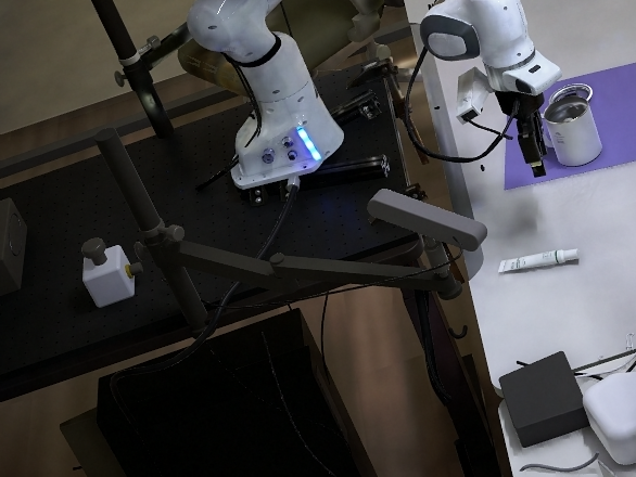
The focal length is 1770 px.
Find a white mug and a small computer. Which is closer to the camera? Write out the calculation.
White mug: pixel (574, 150), depth ~ 317.9 cm
Small computer: pixel (537, 396), depth ~ 267.8 cm
Depths: 267.8 < 317.9
Closer: small computer
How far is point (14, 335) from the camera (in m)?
3.167
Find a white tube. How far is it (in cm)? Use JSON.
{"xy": [536, 262], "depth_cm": 299.2}
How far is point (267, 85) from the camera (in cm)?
316.6
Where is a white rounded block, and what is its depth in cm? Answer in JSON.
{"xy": [623, 421], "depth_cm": 253.3}
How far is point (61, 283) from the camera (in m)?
3.258
